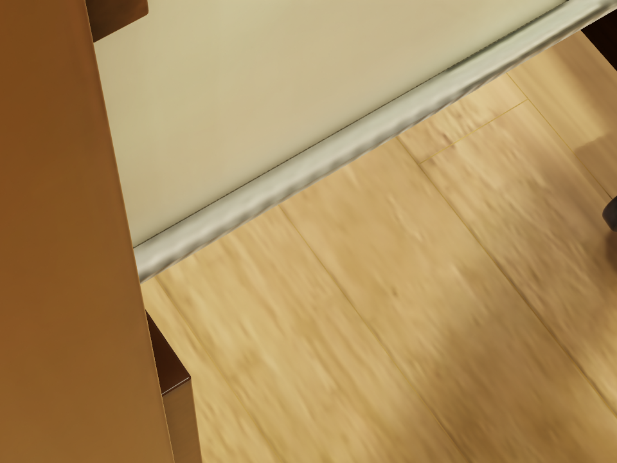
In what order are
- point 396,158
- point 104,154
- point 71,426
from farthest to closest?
point 396,158 → point 71,426 → point 104,154

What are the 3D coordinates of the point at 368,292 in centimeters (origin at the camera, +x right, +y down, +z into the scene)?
(5.6, 5.7, 134.1)

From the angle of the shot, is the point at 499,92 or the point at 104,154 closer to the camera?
the point at 104,154

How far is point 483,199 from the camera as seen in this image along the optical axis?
1.386m

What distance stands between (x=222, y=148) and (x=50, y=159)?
0.423ft

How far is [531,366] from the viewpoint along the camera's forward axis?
51.77 inches

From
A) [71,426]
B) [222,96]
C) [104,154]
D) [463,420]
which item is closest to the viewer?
[104,154]

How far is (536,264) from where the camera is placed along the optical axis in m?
1.359

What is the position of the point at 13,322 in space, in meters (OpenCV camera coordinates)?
(-0.076, 0.024, 0.374)

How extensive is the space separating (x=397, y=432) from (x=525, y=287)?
0.188 m

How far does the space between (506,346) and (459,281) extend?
0.077 metres

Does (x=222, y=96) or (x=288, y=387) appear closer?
(x=222, y=96)

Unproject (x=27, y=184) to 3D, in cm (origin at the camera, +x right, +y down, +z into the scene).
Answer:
(-6.3, -1.1, 32.1)

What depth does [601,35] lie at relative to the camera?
1.872 feet

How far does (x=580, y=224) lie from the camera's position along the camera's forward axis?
4.524 feet

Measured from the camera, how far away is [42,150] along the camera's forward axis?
0.313m

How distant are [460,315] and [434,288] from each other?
0.117ft

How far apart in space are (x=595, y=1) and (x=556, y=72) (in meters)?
0.956

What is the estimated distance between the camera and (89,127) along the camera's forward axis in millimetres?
318

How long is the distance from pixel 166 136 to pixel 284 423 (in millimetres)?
890

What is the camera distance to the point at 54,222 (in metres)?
0.343

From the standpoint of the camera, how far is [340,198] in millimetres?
1382

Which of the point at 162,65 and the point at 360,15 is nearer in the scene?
the point at 162,65
